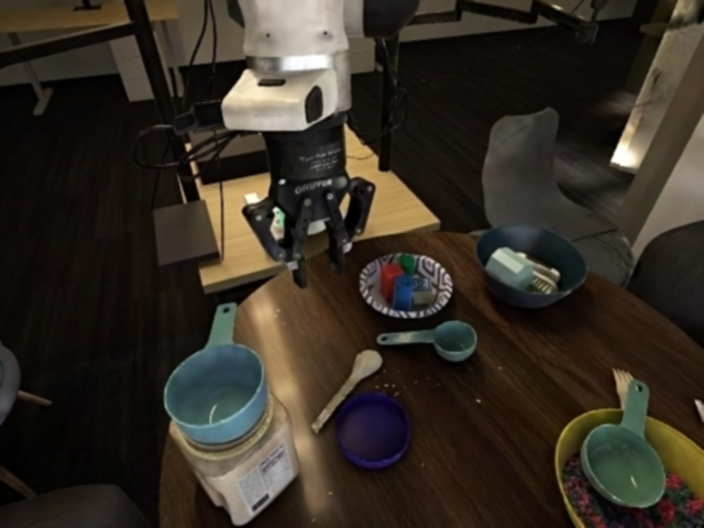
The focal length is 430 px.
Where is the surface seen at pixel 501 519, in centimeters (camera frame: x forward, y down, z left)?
(47.6, 28.2, -16.4)

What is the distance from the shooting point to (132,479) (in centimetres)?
155.4

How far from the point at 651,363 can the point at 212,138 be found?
0.66 meters

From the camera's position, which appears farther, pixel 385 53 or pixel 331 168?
pixel 385 53

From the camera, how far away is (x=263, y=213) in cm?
39.8

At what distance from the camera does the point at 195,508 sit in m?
0.49

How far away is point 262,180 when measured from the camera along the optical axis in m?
1.50

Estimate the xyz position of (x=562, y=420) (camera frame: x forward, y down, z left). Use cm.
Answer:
(56.2, 20.4, -27.4)

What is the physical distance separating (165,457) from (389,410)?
28.6 centimetres

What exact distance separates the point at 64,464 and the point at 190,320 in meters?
0.75

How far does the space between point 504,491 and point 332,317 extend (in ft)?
1.11

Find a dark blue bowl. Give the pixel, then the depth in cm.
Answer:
(575,263), 71.4 cm

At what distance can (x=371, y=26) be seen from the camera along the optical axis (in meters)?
0.41

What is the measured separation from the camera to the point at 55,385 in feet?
6.07

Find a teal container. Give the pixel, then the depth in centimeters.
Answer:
(224, 389), 44.6 centimeters

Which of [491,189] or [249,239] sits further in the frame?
[491,189]

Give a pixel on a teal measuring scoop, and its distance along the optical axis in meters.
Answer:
(453, 348), 0.645 meters

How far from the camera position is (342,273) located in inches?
18.95

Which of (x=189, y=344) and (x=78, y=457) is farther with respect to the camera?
(x=189, y=344)

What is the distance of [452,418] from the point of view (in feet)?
1.86
